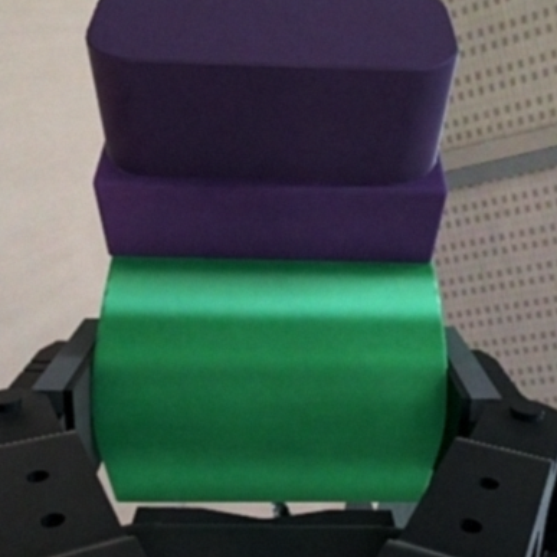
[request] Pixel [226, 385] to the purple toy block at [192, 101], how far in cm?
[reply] 4.8
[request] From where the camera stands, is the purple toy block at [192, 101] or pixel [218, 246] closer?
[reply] purple toy block at [192, 101]
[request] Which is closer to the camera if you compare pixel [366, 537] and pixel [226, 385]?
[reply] pixel [366, 537]
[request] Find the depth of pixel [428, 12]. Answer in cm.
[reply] 12.5
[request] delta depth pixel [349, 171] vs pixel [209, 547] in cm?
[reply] 4.7
